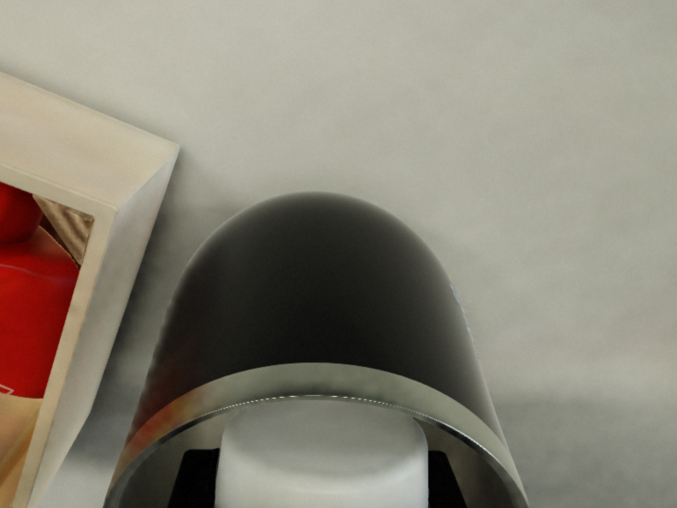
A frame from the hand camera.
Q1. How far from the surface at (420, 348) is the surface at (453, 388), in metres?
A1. about 0.009 metres

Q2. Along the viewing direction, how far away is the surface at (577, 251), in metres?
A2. about 0.199 metres

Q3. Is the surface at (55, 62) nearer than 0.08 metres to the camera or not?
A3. no

